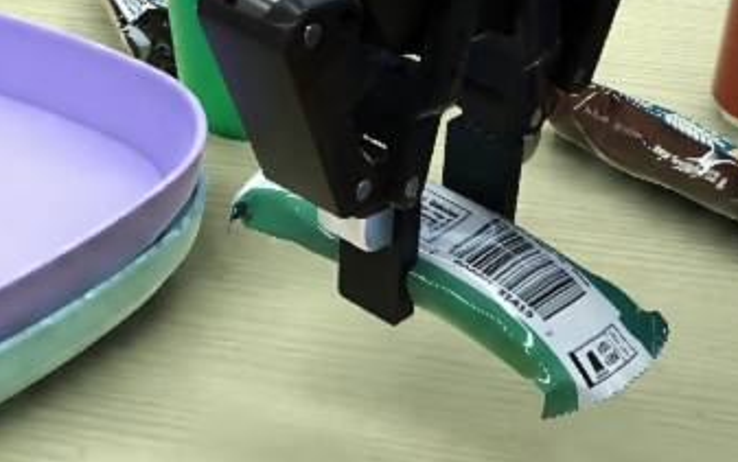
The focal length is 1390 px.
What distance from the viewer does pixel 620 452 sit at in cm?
41.8

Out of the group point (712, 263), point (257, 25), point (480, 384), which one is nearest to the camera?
point (257, 25)

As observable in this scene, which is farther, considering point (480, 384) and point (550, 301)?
point (480, 384)

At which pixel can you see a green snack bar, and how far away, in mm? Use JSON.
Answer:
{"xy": [598, 357], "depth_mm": 346}

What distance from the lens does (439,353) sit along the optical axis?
454 millimetres

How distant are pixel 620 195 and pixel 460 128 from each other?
0.186 metres

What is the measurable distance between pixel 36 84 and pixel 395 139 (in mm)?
243

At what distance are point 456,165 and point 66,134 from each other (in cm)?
19.1

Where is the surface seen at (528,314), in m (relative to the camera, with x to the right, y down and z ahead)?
(0.039, 0.021, 0.341)

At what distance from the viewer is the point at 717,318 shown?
0.478m

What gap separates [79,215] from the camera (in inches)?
18.38

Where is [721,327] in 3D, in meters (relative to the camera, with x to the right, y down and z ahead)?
(0.121, 0.033, 0.474)

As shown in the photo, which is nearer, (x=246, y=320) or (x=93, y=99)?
(x=246, y=320)

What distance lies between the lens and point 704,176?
516 mm

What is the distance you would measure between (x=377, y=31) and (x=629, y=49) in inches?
14.08

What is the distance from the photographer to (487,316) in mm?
340

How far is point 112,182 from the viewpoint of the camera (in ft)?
1.594

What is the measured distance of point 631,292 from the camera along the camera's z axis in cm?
48.9
